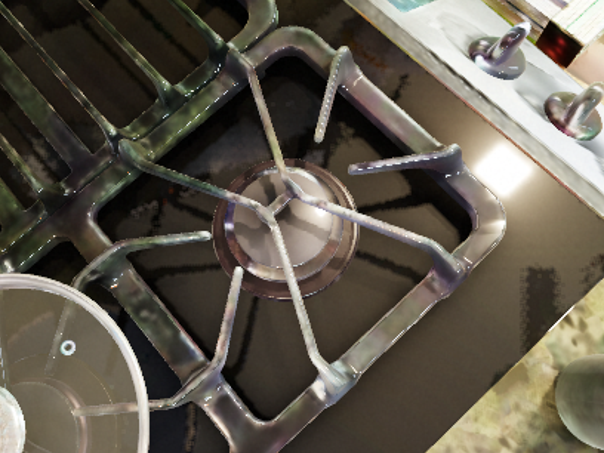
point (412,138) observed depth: 40.2 centimeters.
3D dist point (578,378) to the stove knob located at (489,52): 24.6 centimeters.
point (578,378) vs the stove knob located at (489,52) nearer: Point (578,378).
